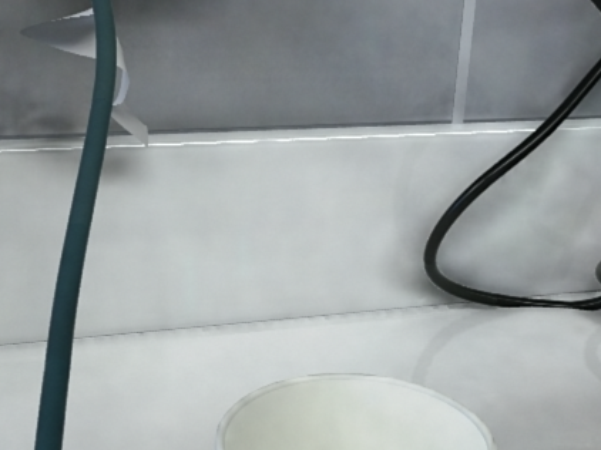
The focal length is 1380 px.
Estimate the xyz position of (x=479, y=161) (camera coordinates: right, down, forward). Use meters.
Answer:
(0.103, -0.036, 0.790)

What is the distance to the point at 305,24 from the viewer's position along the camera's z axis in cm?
74.1

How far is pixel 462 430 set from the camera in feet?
1.507

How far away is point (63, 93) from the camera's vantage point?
0.714m

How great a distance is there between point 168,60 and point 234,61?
35 mm

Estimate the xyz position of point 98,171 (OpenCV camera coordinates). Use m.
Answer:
(-0.073, -0.020, 0.510)

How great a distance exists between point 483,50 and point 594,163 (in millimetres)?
102

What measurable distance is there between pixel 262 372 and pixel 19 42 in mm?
209

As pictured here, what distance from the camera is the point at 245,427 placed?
459 mm

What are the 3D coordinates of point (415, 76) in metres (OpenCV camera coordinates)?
(0.064, -0.084, 0.773)

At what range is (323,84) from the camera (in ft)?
2.485

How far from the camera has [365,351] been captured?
2.486 feet

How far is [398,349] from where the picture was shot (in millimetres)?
762

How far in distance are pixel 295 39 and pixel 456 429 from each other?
0.331m

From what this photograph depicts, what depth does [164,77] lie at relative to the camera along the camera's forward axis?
728 mm

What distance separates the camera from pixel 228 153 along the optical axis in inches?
29.12
